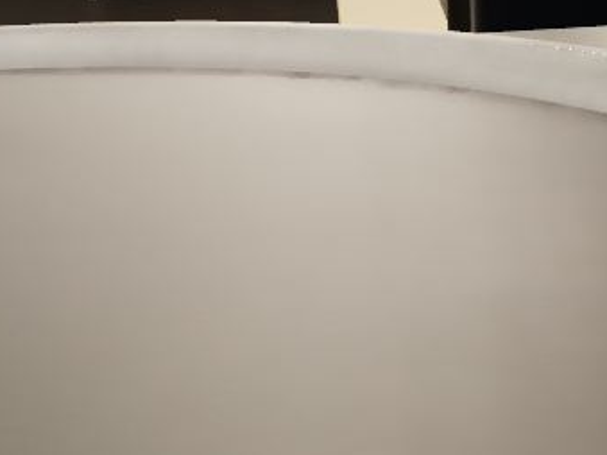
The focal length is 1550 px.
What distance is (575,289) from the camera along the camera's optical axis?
23.7 cm

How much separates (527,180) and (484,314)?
0.070m

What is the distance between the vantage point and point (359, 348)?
220 millimetres

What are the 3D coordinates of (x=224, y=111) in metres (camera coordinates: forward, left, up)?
(0.364, 0.018, 0.027)

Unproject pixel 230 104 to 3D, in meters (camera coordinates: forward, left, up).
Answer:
(0.371, 0.017, 0.029)

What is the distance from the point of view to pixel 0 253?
272mm

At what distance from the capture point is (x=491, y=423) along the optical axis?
0.636 ft

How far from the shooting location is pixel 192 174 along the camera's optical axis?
1.027 ft

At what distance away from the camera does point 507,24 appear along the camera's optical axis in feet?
2.954

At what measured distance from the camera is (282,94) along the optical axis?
0.378 meters

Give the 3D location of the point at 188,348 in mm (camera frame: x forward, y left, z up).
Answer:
(224, 17, -17)

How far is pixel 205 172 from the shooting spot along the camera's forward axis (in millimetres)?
314

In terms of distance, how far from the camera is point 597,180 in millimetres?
291
